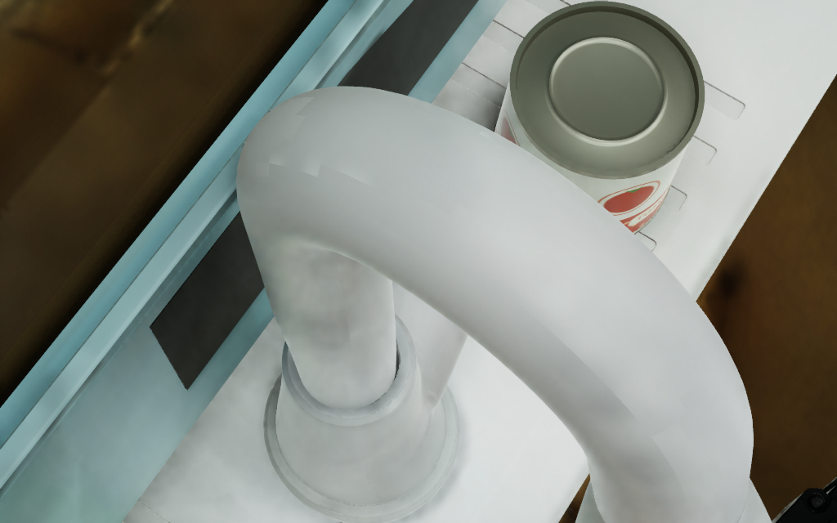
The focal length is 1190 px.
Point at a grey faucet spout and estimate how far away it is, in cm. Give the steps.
Location: (305, 172)
Opposite edges: (236, 186), (752, 429)
Apparent span = √((752 − 236)² + (429 − 186)²) = 570 px
True span ≈ 6.7 cm
Distance = focal length × true span / apparent span = 1190 × 6.7 / 570 = 14.0 cm
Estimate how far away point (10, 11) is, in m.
0.18
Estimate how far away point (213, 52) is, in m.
0.19
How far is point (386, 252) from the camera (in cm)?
12.6
